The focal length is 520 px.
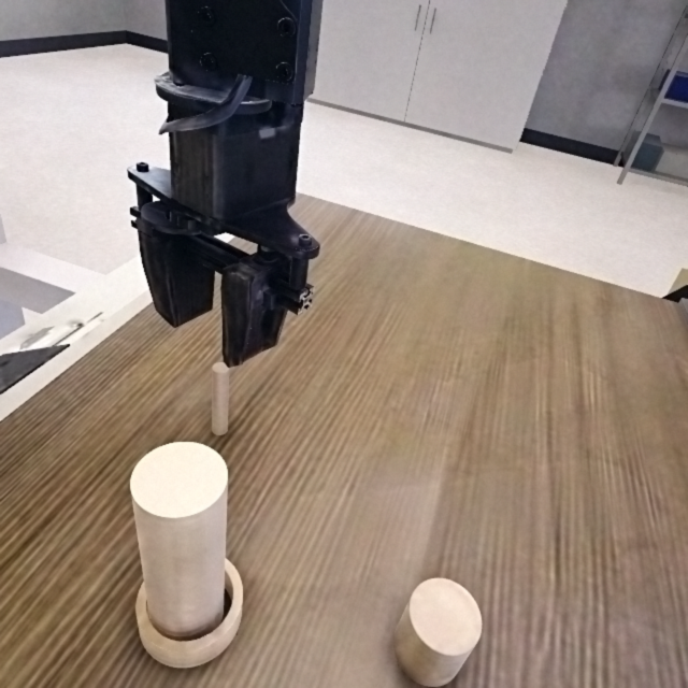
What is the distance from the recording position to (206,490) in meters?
0.159

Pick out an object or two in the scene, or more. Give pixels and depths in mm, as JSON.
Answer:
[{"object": "short pale cylinder", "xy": [433, 657], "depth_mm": 192}, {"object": "pale ring", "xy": [186, 649], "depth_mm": 190}, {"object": "thick pale cylinder", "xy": [191, 527], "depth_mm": 155}]

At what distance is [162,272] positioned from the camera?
0.745ft

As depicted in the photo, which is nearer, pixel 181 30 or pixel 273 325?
pixel 181 30

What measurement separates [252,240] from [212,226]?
0.72 inches

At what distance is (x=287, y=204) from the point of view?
0.724 feet

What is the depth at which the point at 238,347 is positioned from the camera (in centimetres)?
22.0

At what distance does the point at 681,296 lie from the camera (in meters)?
0.527

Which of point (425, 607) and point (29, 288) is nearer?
point (425, 607)

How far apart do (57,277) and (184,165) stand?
1.170 ft

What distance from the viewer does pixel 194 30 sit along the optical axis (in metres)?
0.157

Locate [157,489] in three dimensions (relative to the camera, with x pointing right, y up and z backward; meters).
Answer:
(-0.056, -0.044, -0.156)

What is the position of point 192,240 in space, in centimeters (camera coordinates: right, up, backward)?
(-6.5, 4.4, -22.3)

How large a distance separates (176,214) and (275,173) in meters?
0.043

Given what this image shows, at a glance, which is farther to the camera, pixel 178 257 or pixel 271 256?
pixel 178 257

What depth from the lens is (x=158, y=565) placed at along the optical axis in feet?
0.547

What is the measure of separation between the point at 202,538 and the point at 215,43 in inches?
5.98

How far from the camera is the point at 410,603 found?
0.661ft
